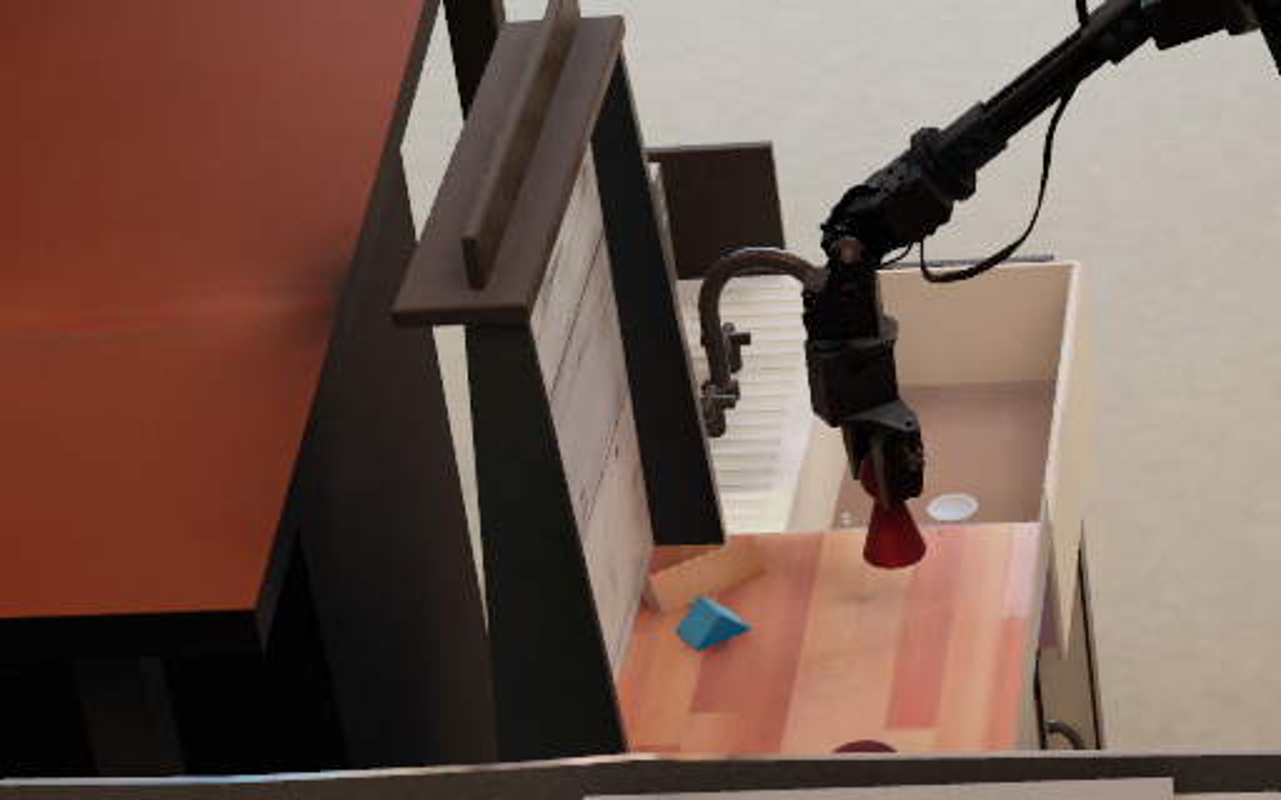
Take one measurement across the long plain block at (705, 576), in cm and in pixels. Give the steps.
Actual size ≈ 7.7 cm
Edge pixels: (647, 599), (759, 555)
Size in the image = √((759 - 647)² + (599 - 555)²) = 120 px
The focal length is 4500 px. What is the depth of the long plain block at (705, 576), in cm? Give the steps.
Depth = focal length · actual size / size in the image = 4500 · 7.7 / 120 = 288.8 cm
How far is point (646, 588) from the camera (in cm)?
278.1
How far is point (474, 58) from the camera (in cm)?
357.0
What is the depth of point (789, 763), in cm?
230.9
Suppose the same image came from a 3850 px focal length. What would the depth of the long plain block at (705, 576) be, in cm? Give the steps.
Depth = focal length · actual size / size in the image = 3850 · 7.7 / 120 = 247.0 cm
